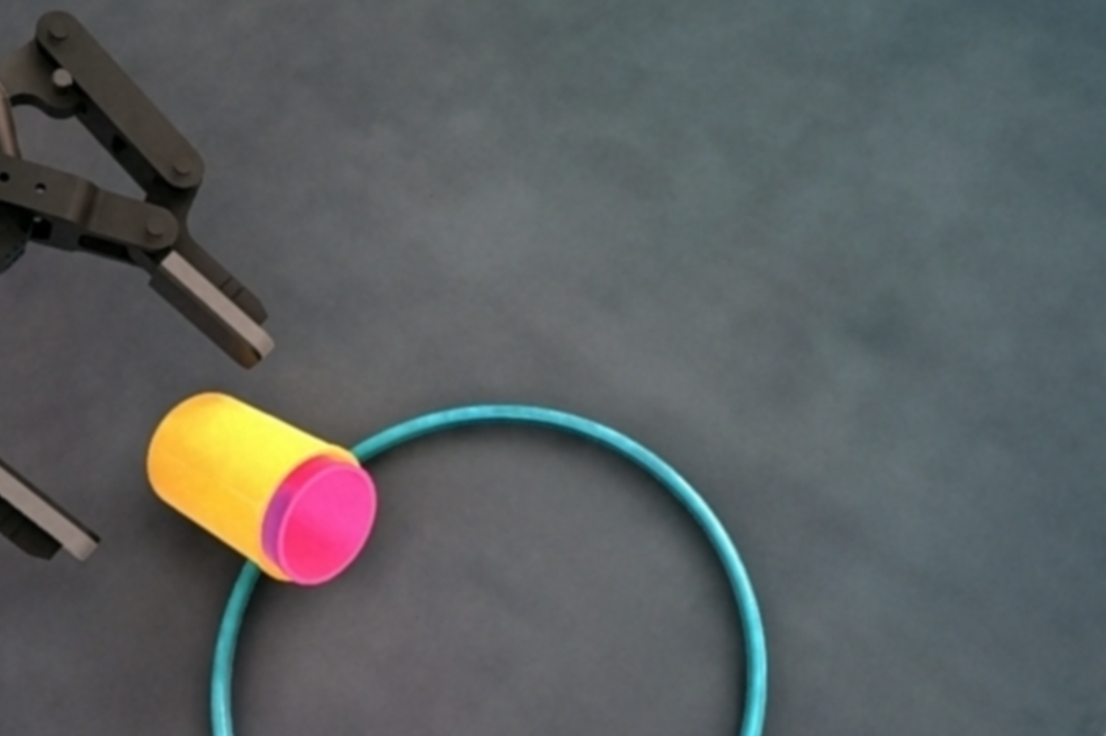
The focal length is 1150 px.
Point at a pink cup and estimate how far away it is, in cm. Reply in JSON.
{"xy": [293, 533], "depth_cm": 31.7}
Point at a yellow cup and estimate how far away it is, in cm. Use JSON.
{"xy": [226, 440], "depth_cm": 30.3}
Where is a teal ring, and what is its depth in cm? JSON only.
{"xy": [671, 476], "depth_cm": 31.6}
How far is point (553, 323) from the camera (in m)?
0.357
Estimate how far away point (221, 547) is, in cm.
33.1
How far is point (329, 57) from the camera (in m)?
0.438
